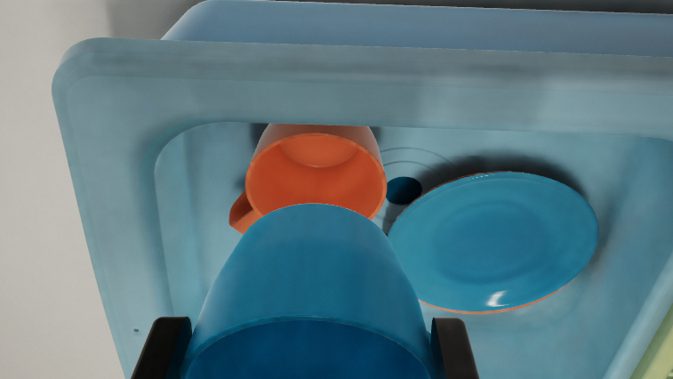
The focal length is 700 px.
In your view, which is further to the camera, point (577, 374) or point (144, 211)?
point (577, 374)

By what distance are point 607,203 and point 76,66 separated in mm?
235

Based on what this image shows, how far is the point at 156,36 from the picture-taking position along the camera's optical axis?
31.5cm

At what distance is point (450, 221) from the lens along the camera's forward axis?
324 millimetres

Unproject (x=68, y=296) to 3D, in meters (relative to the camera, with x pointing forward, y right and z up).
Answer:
(0.436, -0.166, -0.066)

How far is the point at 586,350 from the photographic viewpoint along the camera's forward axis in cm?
34.5

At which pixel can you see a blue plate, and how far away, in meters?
[492, 255], 0.341 meters

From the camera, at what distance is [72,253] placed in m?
0.410

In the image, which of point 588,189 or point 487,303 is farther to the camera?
point 487,303

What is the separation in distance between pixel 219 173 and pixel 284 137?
0.232ft

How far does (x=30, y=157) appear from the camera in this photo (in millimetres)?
362

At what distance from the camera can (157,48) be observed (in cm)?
21.7

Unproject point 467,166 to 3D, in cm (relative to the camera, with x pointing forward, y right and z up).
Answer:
(31.5, 5.9, 1.0)

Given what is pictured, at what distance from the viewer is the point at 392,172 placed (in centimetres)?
32.1

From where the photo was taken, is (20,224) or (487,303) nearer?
(487,303)

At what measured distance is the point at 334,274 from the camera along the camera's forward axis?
14.0cm

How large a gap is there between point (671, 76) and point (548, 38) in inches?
2.44

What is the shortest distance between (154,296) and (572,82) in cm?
17.9
